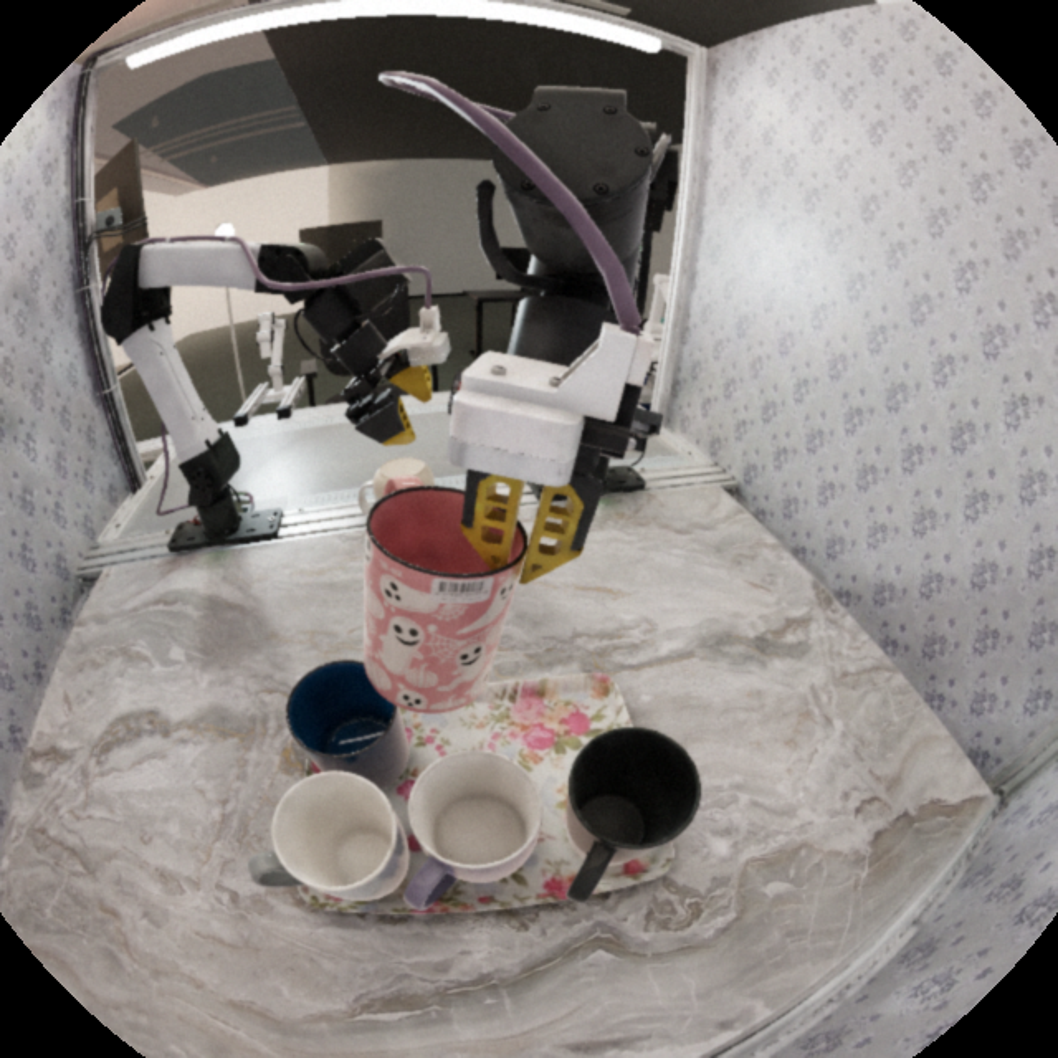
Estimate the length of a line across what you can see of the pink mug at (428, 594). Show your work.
Real size ≈ 13.8 cm
Opposite edges: (396, 705), (459, 489)
Size in the image = sqrt((459 - 396)^2 + (705 - 489)^2) = 225 px
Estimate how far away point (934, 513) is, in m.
0.42
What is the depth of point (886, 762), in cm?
33.1
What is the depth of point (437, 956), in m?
0.21
